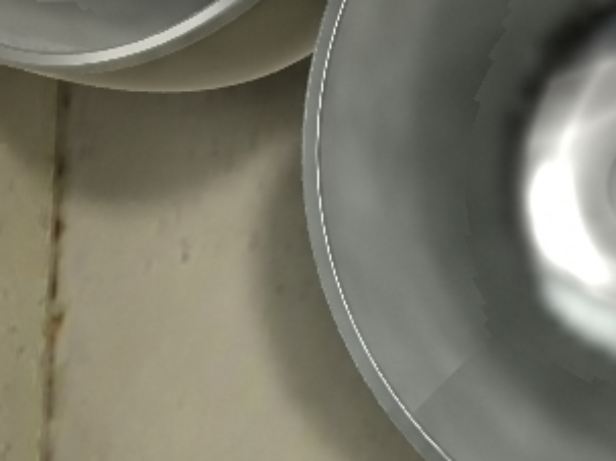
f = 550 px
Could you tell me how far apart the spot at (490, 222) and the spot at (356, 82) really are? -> roughly 1.6 inches
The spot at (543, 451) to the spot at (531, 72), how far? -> roughly 2.8 inches
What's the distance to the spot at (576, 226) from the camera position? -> roughly 4.1 inches
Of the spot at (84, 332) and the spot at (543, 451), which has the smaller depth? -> the spot at (543, 451)
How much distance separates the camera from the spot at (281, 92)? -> roughly 5.5 inches
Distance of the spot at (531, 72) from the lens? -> roughly 4.0 inches
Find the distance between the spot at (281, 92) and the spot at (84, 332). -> roughly 3.3 inches
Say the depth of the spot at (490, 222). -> roughly 4.1 inches
